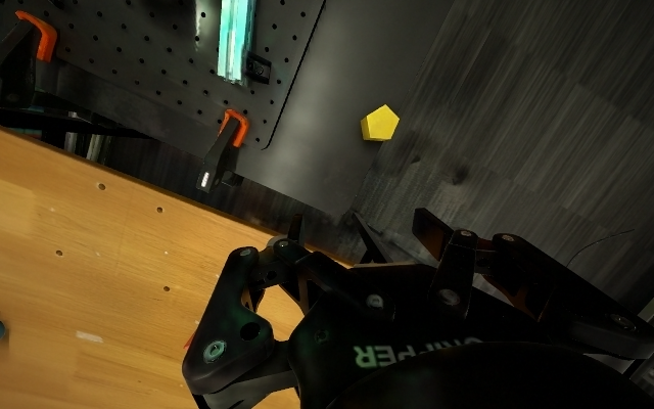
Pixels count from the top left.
the yellow block at (386, 123) to pixel (391, 185) dist = 0.84 m
pixel (561, 84) to pixel (197, 272) dist = 1.60 m
pixel (321, 67) to pixel (212, 184) dist = 0.20 m
pixel (593, 230) to pixel (248, 405) dist = 1.87 m
the yellow block at (386, 123) distance from viewpoint = 0.24 m
pixel (561, 84)-pixel (197, 272) closer to camera = pixel (197, 272)
